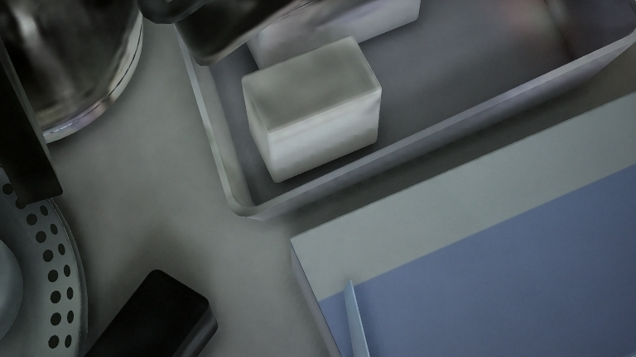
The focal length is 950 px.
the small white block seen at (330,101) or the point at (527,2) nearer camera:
small white block seen at (330,101)
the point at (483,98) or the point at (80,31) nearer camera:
point at (80,31)
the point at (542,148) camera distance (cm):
50.2
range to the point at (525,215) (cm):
48.9
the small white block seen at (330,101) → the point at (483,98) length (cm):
12.1
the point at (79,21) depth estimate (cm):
49.9
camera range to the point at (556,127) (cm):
50.6
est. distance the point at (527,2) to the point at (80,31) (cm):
28.5
